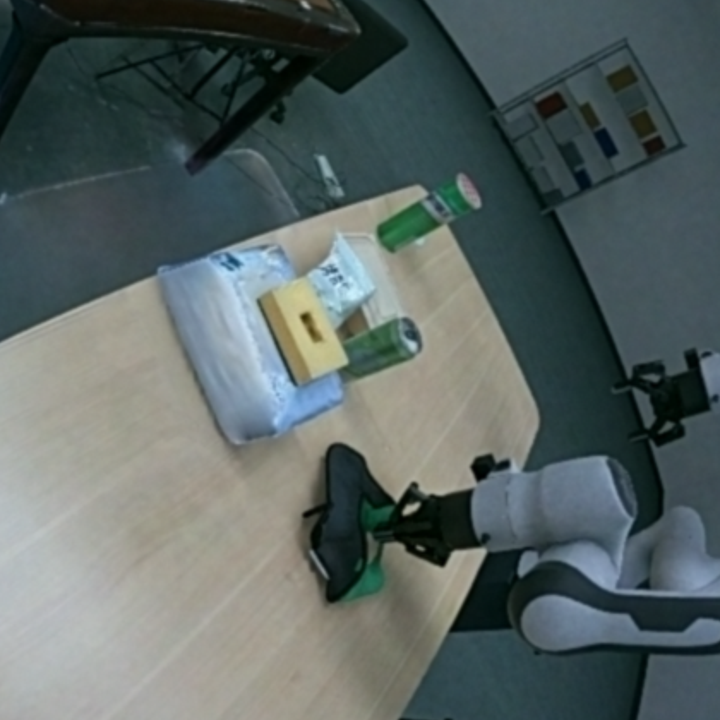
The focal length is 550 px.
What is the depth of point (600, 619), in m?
0.42
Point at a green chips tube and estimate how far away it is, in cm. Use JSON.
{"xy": [417, 213], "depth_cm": 95.7}
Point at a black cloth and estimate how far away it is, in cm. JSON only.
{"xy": [347, 468], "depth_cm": 72.5}
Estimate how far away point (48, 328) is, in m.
0.52
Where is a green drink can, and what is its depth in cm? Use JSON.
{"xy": [376, 348], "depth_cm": 70.4}
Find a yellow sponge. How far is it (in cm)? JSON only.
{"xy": [294, 314], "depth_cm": 56.2}
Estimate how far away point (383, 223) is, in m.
1.02
